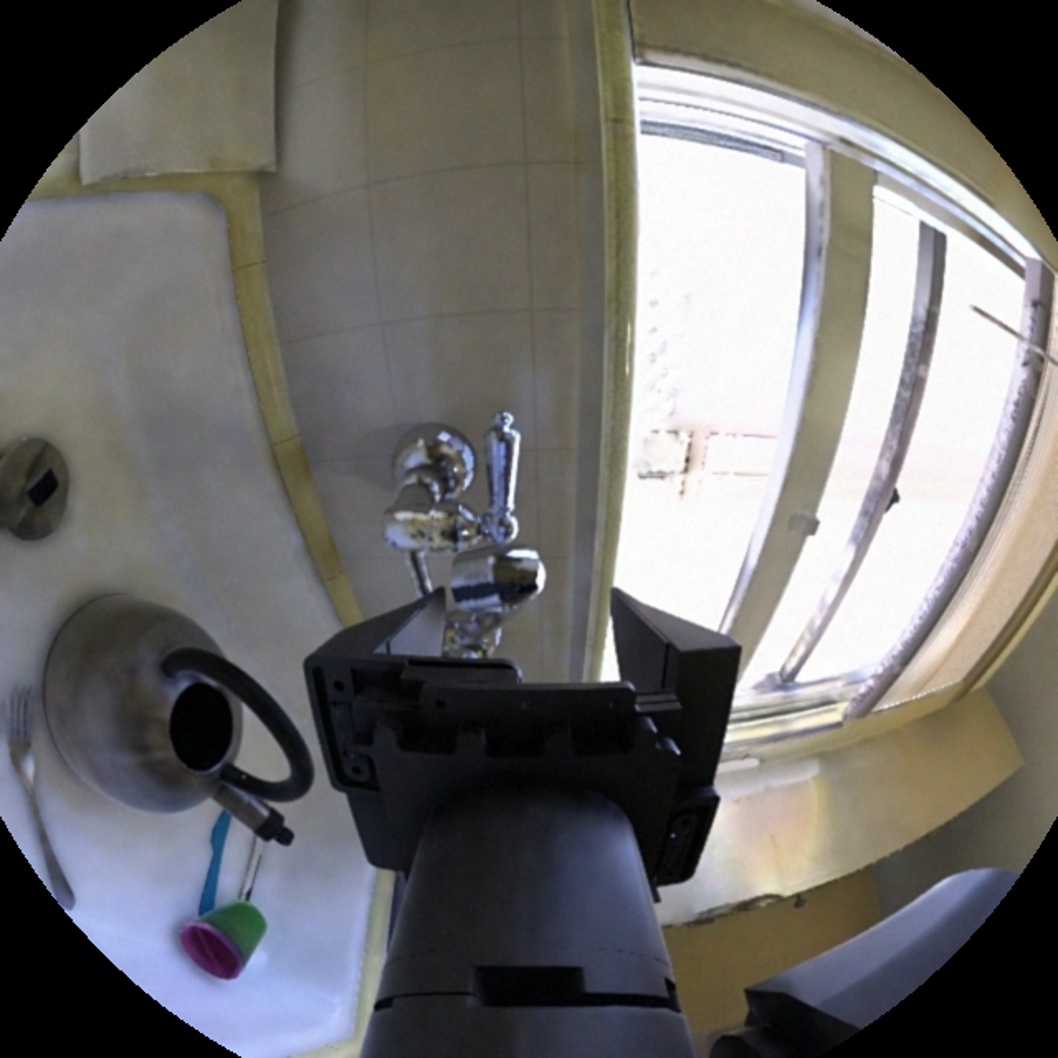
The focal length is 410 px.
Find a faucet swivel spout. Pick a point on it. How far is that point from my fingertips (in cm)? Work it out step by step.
Where the fingertips would meet: pixel (528, 600), depth ~ 18.4 cm
Faucet swivel spout: pixel (483, 584), depth ~ 16.4 cm
Ahead = object depth - fingertip depth = 16.4 - 18.4 = -2.0 cm
Right of the fingertips ~ -1.8 cm
Down from the fingertips ~ -1.0 cm
Distance = sqrt(ahead**2 + right**2 + down**2) = sqrt((-2.0)**2 + (-1.8)**2 + (-1.0)**2) = 2.9 cm
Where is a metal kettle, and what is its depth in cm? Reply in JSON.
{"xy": [154, 736], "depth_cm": 17.4}
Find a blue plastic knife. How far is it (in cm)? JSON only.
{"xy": [215, 840], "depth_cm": 28.3}
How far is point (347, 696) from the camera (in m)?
0.100
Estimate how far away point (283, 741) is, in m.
0.203
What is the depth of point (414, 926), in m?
0.047
